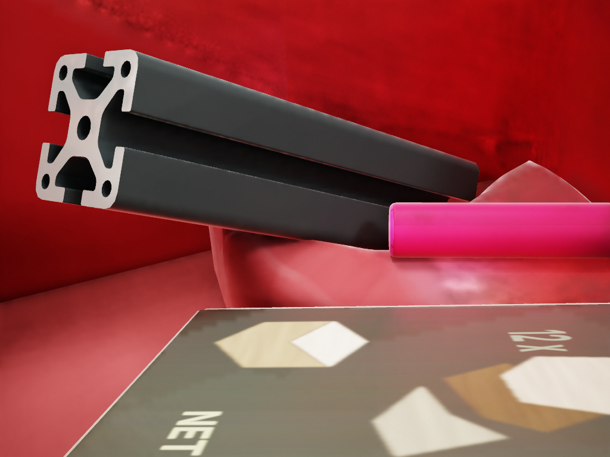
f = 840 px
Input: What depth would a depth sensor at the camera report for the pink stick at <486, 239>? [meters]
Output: ~0.249 metres
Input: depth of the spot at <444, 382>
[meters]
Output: ~0.157 metres
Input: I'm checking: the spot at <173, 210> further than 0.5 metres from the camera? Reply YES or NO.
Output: NO
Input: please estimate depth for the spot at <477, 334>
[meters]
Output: ~0.192 metres
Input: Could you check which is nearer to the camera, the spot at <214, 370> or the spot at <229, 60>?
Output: The spot at <214, 370>
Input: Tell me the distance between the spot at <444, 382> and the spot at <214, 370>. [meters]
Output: ~0.046 metres
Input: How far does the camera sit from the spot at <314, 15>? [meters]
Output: ~0.315 metres
